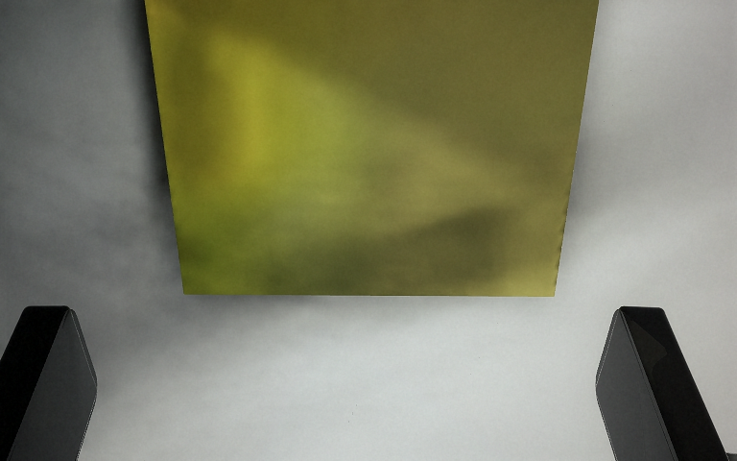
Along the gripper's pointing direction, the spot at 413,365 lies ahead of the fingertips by 22 mm.
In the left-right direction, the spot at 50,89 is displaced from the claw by 59 mm left.
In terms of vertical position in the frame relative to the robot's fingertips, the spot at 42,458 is further down.
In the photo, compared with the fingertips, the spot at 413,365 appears lower.
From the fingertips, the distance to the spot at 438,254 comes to 23 mm.
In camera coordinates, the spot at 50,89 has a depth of 156 mm.
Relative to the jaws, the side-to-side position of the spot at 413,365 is 14 mm right.
